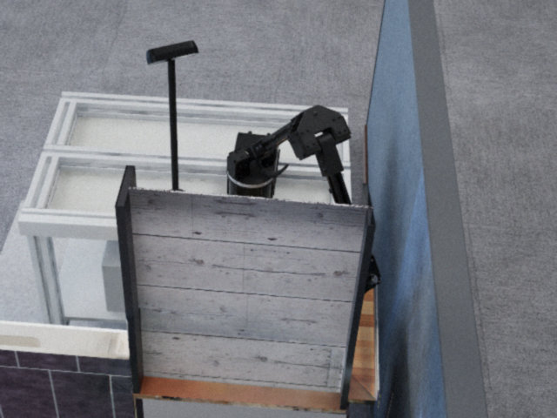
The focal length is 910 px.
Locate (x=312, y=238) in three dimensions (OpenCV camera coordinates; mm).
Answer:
(48, 41, 1285)

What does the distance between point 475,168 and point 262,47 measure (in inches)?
36.52

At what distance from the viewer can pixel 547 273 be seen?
2538mm

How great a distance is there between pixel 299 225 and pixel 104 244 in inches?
43.29

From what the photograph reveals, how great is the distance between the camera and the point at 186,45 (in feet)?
5.247

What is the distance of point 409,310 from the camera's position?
1.656 metres

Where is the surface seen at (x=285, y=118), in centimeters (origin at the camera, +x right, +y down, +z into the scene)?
(1.7, -20.7, 209.5)

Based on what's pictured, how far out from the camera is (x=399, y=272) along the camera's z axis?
6.043 feet

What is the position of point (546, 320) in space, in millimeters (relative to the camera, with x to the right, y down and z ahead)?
(707, 293, 2413)

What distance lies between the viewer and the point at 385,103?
2.379 metres

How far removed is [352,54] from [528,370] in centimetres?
144.2

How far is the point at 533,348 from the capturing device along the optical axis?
7.676 feet

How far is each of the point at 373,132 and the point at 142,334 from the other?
1.349 meters

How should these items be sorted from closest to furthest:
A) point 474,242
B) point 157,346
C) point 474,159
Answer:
point 157,346
point 474,242
point 474,159

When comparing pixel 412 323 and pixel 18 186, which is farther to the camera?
pixel 18 186

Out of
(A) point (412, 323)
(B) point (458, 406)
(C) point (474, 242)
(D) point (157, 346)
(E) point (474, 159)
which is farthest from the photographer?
(E) point (474, 159)

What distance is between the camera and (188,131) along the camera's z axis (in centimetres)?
208.6

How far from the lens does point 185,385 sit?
1519mm

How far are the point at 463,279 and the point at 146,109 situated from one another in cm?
96.3

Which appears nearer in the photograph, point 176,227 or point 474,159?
point 176,227

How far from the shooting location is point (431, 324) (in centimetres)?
141.2

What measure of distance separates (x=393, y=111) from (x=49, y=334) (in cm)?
99.1

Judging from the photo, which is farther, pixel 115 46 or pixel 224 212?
pixel 115 46
